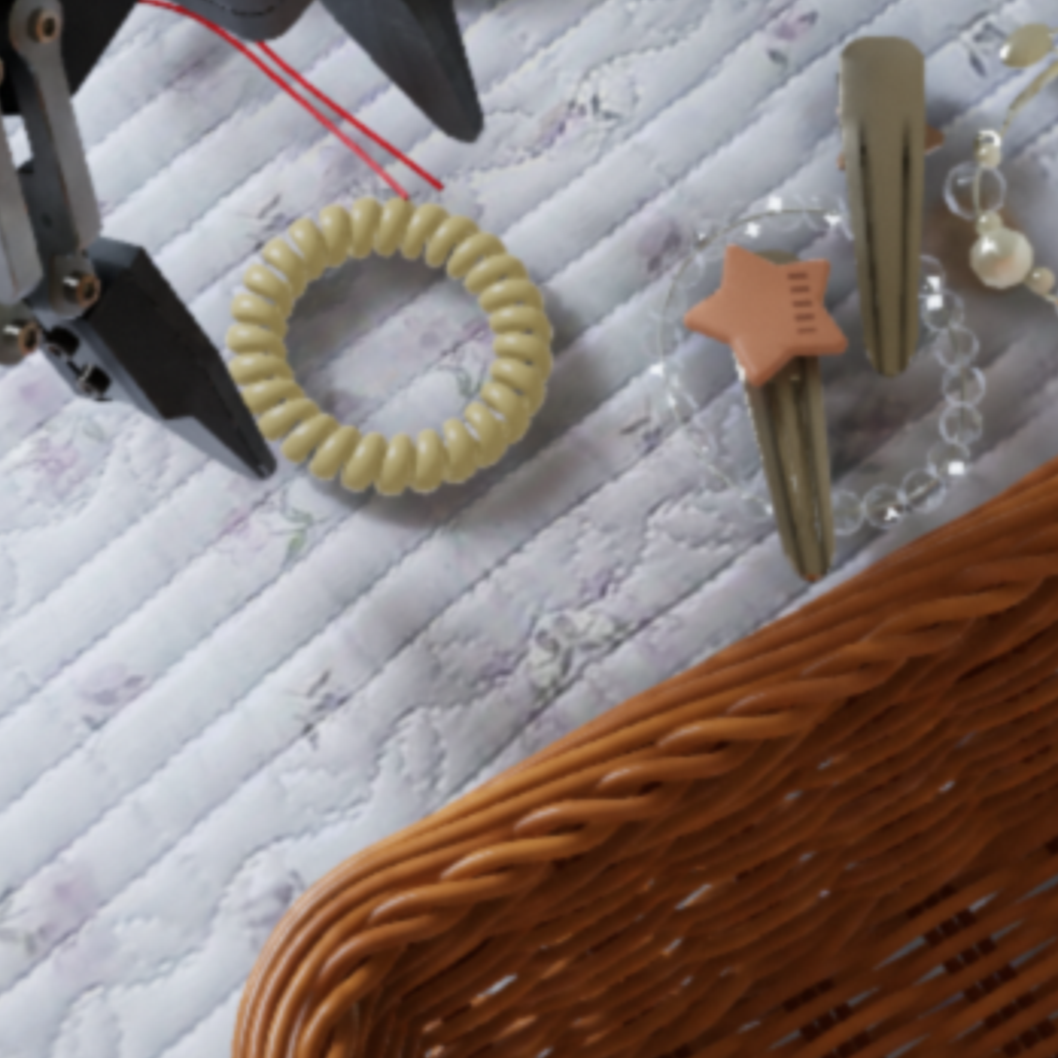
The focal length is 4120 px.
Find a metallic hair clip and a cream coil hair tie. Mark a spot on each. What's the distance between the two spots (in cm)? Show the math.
Metallic hair clip: at (867, 95), depth ≈ 69.9 cm
Cream coil hair tie: at (439, 232), depth ≈ 69.6 cm
Difference in the image plane ≈ 7.6 cm
Depth difference = 69.9 − 69.6 = 0.3 cm
Total distance = √(difference in the image plane² + depth difference²) = √(7.6² + 0.3²) = 7.6 cm
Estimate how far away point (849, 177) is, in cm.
69.3
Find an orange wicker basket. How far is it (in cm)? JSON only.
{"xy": [472, 907], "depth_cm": 59.6}
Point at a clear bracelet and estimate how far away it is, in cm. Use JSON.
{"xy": [703, 250], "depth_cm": 69.6}
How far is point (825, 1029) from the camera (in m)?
0.627
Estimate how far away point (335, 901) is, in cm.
58.7
